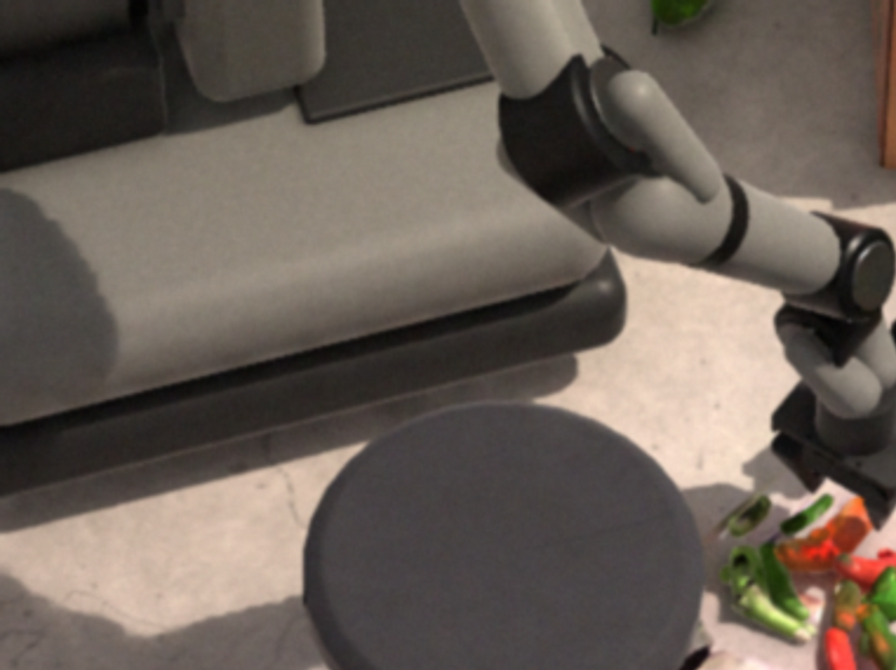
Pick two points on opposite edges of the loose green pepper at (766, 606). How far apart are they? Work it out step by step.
True size ≈ 7.3 cm
Endpoints: (729, 557), (790, 639)
Size in pixels = √((790 − 729)² + (639 − 557)²) = 102 px
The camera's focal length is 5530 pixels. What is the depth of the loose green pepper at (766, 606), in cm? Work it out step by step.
Depth = focal length × true size ÷ size in pixels = 5530 × 7.3 ÷ 102 = 395.8 cm
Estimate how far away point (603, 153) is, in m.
3.372
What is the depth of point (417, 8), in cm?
386.7
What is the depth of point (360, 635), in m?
3.390
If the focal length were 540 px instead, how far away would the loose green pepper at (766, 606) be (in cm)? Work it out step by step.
Depth = focal length × true size ÷ size in pixels = 540 × 7.3 ÷ 102 = 38.6 cm
